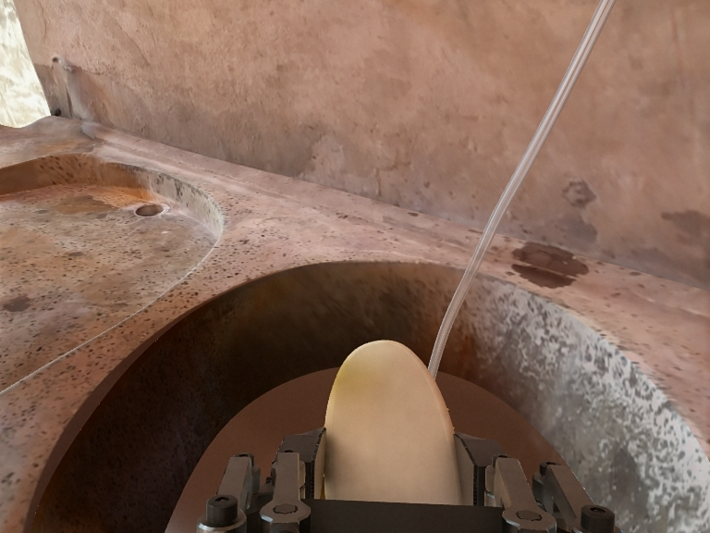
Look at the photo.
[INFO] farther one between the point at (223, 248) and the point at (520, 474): the point at (223, 248)
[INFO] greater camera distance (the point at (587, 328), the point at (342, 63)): the point at (342, 63)
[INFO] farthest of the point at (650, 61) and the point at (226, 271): the point at (226, 271)
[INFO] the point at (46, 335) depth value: 48.4 centimeters
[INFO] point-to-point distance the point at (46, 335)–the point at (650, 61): 56.0 centimeters
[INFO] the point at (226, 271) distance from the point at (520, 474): 43.7 centimeters
